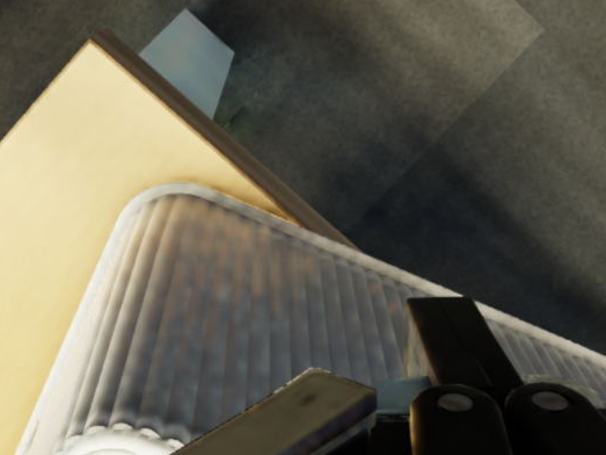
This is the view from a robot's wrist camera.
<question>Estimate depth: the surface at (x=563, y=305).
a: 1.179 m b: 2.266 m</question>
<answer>a</answer>
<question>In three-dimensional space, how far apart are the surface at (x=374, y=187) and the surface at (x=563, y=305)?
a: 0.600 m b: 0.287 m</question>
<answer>b</answer>
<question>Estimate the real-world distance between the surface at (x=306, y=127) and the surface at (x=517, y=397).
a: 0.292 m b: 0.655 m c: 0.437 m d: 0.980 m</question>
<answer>d</answer>
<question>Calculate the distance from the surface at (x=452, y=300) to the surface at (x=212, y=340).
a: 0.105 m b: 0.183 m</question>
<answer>a</answer>
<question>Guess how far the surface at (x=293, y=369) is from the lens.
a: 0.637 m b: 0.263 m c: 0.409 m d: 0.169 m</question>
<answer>b</answer>
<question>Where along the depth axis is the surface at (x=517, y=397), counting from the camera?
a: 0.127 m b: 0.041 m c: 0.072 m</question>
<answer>a</answer>
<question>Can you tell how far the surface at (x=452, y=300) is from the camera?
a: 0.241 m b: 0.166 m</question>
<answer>b</answer>
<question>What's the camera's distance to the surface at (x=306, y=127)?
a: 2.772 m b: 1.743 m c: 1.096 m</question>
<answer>c</answer>
